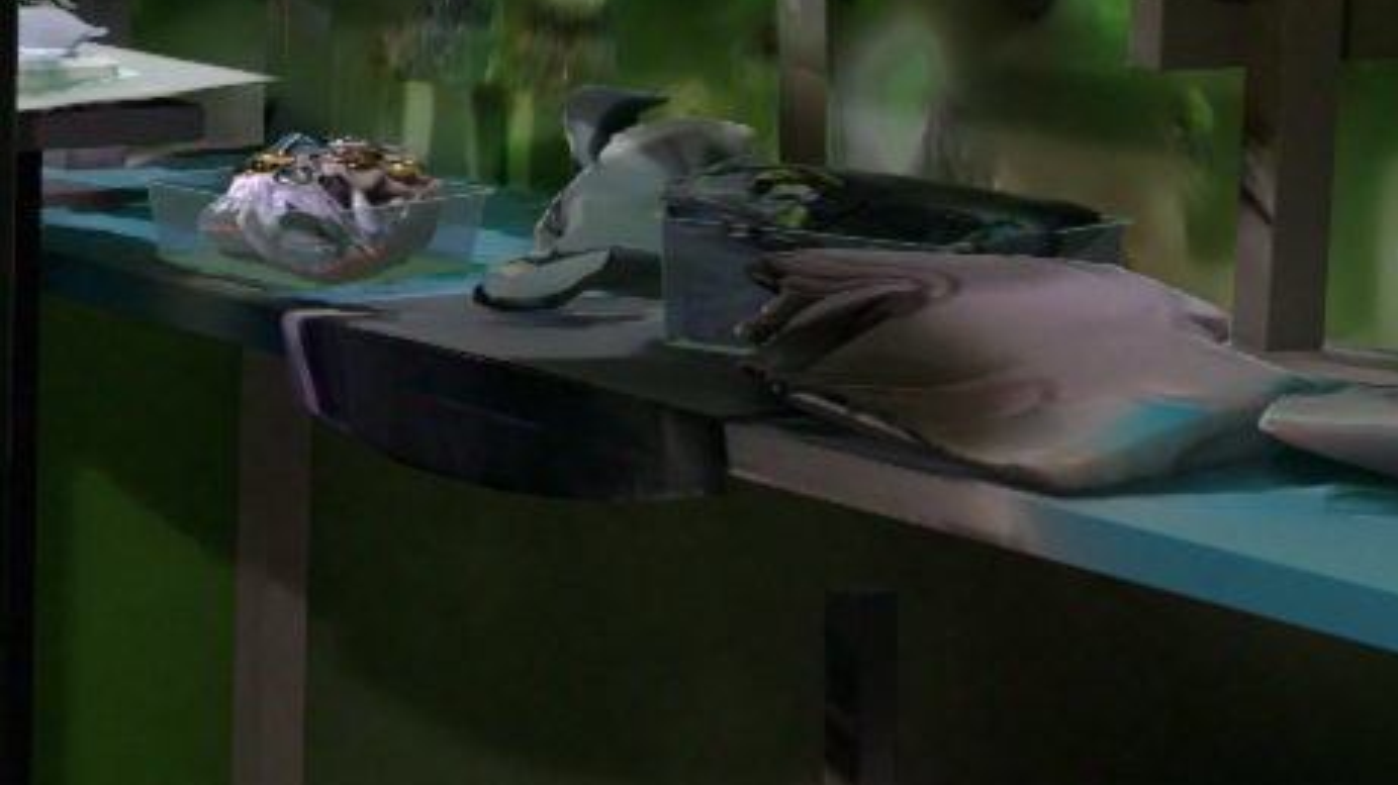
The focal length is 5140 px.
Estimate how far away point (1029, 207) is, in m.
2.763
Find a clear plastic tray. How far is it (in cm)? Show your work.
Position in the image: (389, 240)
Edges: (155, 222), (475, 240)
Span in the image = sqrt((475 - 155)^2 + (240 - 222)^2) = 321 px
True span: about 18.5 cm
Distance from the camera = focal length * true span / span in the image = 5140 * 18.5 / 321 = 296.2 cm
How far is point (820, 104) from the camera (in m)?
3.065
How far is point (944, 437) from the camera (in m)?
2.442
